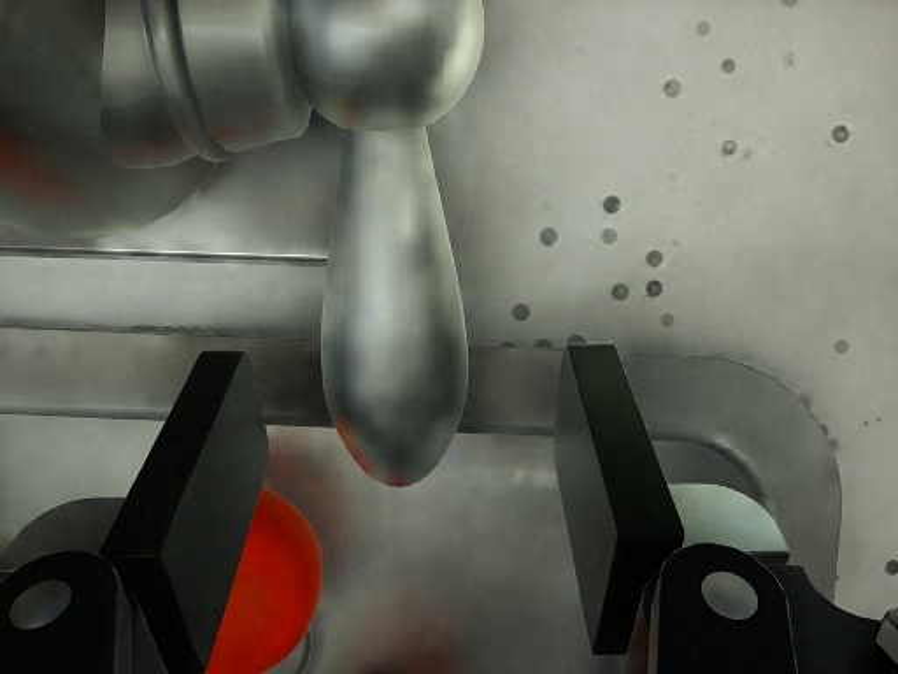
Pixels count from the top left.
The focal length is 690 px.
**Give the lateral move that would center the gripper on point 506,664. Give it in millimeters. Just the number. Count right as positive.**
23

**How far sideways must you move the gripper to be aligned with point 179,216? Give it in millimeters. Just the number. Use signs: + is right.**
-35

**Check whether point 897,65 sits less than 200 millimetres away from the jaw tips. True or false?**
True.

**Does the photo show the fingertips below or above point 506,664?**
Above.

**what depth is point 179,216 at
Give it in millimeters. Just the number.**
108

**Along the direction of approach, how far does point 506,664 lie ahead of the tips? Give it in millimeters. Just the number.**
28

